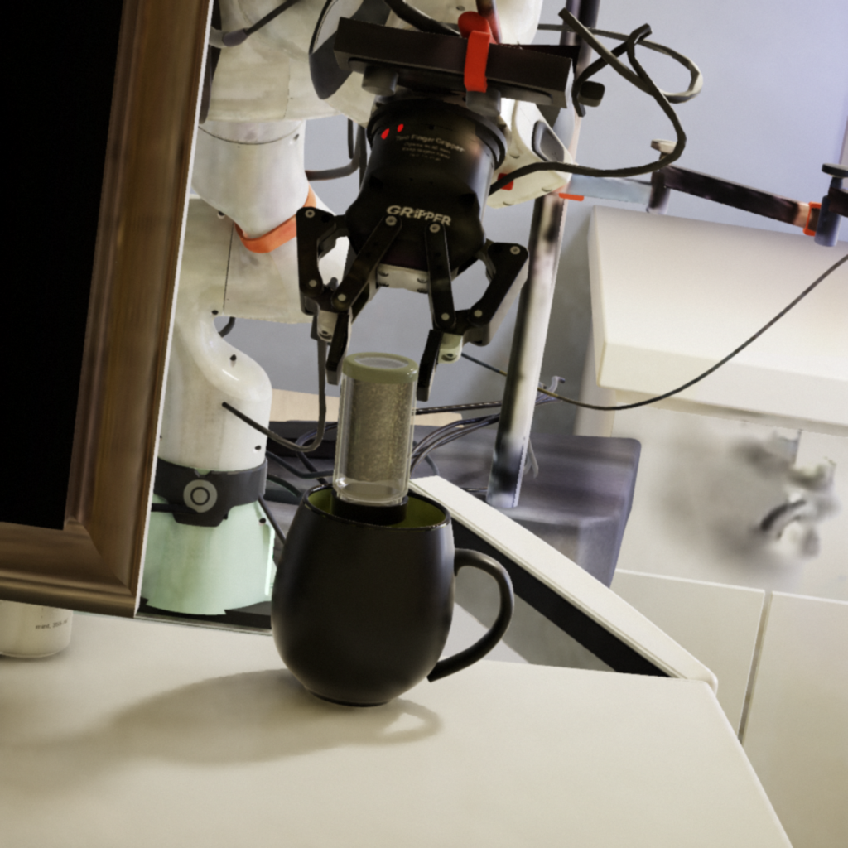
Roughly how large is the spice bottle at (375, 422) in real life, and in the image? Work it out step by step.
Actual span ≈ 8.8 cm
Endpoints: (369, 505), (381, 352)
Span in the image = sqrt((381 - 369)^2 + (505 - 352)^2) = 153 px
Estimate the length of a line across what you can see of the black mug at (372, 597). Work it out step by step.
Actual span ≈ 14.0 cm
Endpoints: (272, 587), (512, 612)
Span in the image = sqrt((512 - 272)^2 + (612 - 587)^2) = 241 px
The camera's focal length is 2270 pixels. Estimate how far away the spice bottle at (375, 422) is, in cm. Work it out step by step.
Distance = focal length * actual span / span in the image = 2270 * 8.8 / 153 = 130.6 cm
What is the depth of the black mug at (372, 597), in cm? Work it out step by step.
Distance = focal length * actual span / span in the image = 2270 * 14.0 / 241 = 131.9 cm
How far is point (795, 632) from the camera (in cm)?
292.6
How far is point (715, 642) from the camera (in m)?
2.935
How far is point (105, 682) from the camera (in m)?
1.290
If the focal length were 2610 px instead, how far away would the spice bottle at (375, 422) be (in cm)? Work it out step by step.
Distance = focal length * actual span / span in the image = 2610 * 8.8 / 153 = 150.1 cm
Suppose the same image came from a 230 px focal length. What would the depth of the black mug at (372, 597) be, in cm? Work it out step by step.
Distance = focal length * actual span / span in the image = 230 * 14.0 / 241 = 13.4 cm
